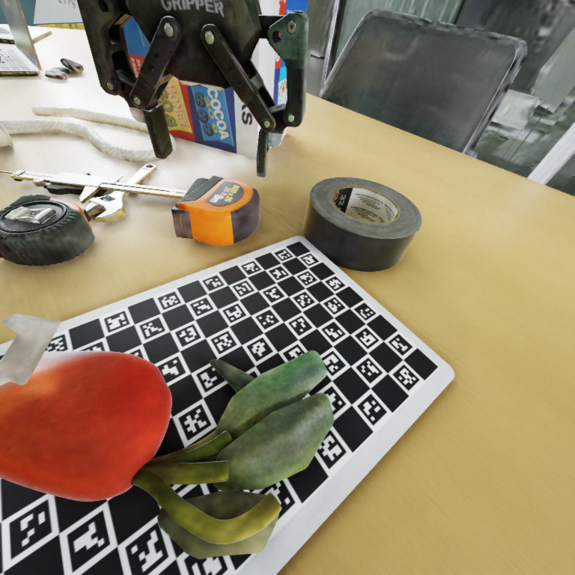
The estimated depth of the silver wrench @ [99, 204] from the camera is 286 mm.
The z-distance from the camera to the open laptop @ [10, 66] is 609 mm.
Between the silver caliper @ [92, 185] and the white rope @ [52, 123], the one lying at greater depth is the white rope.
Measured from the camera, the orange measuring tape @ [217, 221] is 242 mm away.
Between the dark tape roll @ [366, 214] and the radish @ [67, 398], the one that comes first in depth is the radish.
The radish @ [67, 398] lies at a distance from the white rope @ [52, 123] of about 528 mm.
